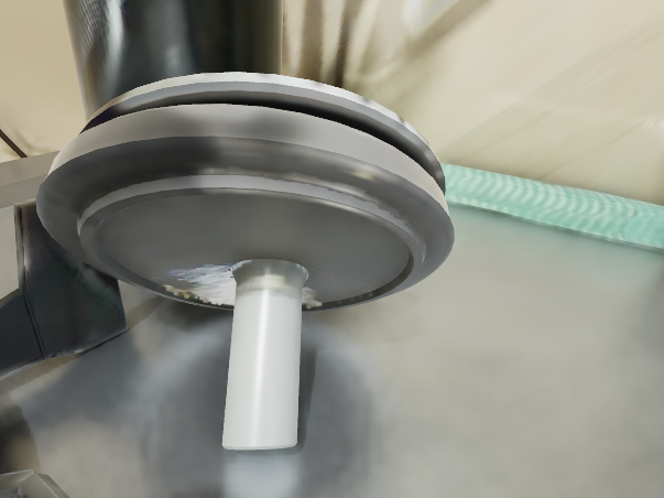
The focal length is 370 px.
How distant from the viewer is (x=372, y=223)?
2.90 inches

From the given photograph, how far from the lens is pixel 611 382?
122mm

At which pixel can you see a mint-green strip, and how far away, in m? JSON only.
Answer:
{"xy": [469, 187], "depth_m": 0.265}

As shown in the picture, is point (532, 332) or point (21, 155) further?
point (21, 155)

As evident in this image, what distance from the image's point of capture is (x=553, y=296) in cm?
16.8

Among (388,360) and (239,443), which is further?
(388,360)

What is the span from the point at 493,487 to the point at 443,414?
0.021 meters

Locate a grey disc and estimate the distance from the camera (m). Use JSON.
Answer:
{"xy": [171, 185], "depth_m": 0.059}

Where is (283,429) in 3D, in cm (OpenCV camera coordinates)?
(-1.0, 3.9, 7.9)

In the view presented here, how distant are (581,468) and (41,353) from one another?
0.145 meters

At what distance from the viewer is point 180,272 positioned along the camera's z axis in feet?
0.327

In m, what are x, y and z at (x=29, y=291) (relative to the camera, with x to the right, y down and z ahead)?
(-0.073, 0.011, 0.093)

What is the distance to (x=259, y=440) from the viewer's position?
0.076 meters

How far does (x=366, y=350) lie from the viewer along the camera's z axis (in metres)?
0.123

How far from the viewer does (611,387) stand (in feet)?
0.393

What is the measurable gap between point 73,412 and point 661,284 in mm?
259

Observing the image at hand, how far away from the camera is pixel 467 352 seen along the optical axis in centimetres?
12.8

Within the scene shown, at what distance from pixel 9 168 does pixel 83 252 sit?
179 mm

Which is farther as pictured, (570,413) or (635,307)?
(635,307)
